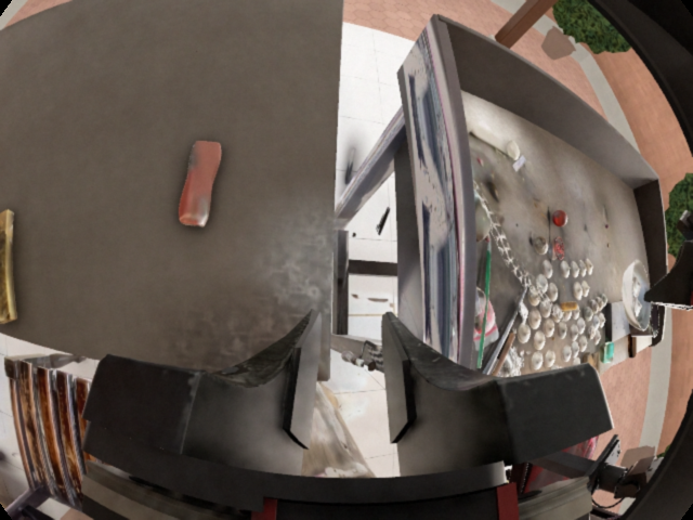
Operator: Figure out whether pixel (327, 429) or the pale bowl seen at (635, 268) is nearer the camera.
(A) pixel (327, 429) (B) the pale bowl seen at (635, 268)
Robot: (B)
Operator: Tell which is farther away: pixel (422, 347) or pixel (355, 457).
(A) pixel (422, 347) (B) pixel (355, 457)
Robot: (B)
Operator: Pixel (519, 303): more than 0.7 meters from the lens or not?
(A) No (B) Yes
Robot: (A)
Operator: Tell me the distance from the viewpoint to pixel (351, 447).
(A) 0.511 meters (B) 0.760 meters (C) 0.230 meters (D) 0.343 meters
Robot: (A)
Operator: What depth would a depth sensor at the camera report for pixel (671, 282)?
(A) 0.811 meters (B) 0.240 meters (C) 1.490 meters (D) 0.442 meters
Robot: (B)
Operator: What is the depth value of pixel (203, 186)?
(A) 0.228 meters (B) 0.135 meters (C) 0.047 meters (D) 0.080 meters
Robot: (A)
